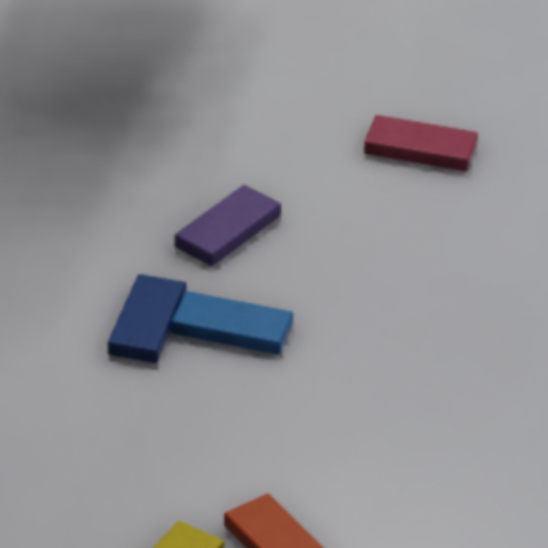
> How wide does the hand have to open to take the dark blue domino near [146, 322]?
approximately 0.02 meters
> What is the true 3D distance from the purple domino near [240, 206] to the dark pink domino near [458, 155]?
approximately 0.09 meters
